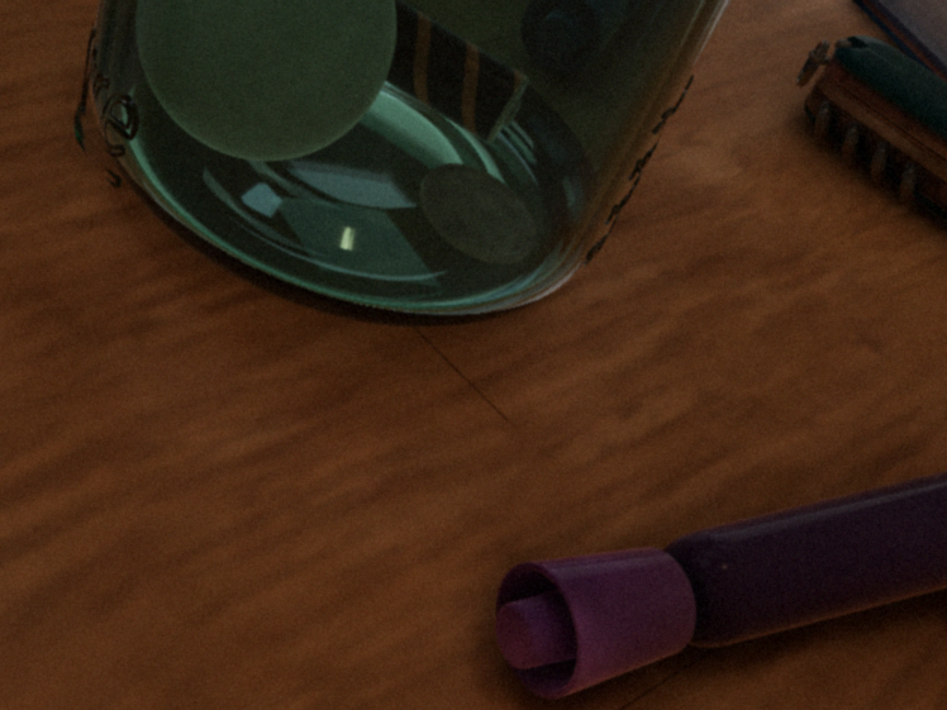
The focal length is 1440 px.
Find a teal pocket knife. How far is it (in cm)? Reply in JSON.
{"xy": [907, 108], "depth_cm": 30.9}
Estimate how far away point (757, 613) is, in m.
0.200
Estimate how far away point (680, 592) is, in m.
0.194
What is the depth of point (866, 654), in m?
0.220
